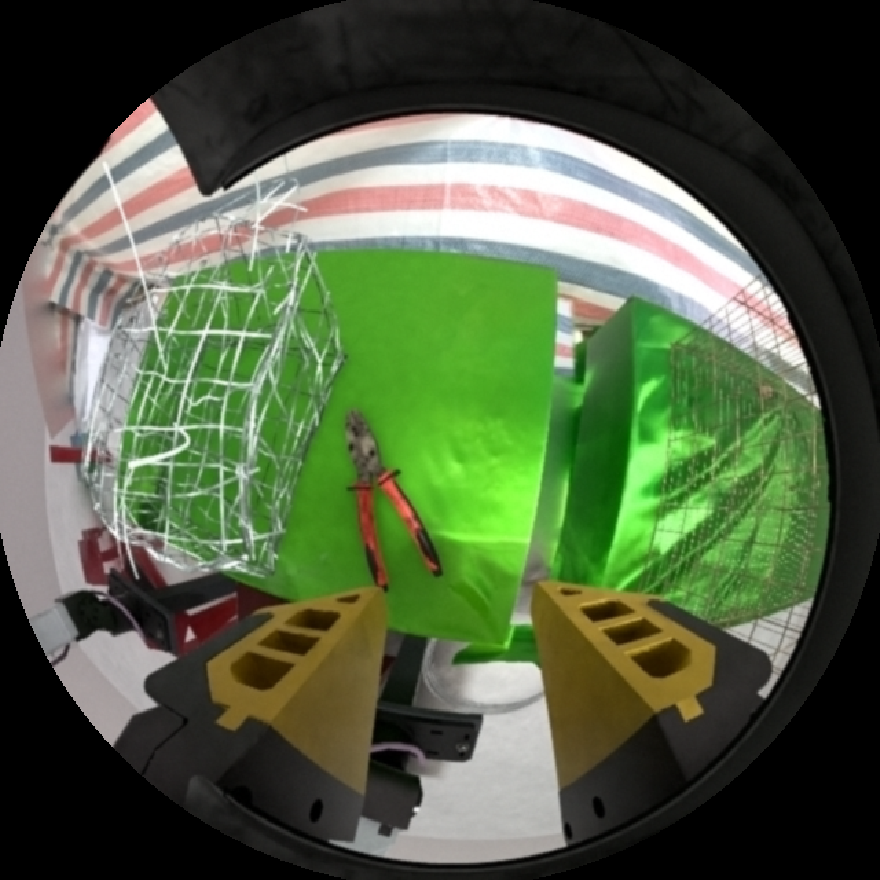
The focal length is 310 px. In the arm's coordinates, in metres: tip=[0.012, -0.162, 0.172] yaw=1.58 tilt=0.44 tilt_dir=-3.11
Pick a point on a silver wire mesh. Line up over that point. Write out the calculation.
Silver wire mesh: at (244, 475)
Spot straight below the gripper: (458, 527)
Offset right in the image: about -0.101 m
Offset up in the image: about 0.042 m
Image right, in the arm's axes = (cos(yaw), sin(yaw)) = (cos(1.58), sin(1.58)) = (-0.009, 1.000)
Image up, in the arm's axes = (-sin(yaw), cos(yaw)) = (-1.000, -0.009)
Move = offset right * image right + offset up * image up = -0.101 * (-0.009, 1.000) + 0.042 * (-1.000, -0.009) = (-0.041, -0.101) m
Goal = tip + move = (0.012, -0.162) + (-0.041, -0.101) = (-0.029, -0.263) m
Distance to move = sqrt((-0.041)^2 + (-0.101)^2) = 0.109 m
Already lined up (within 0.02 m)? 0.109 >= 0.02, so no
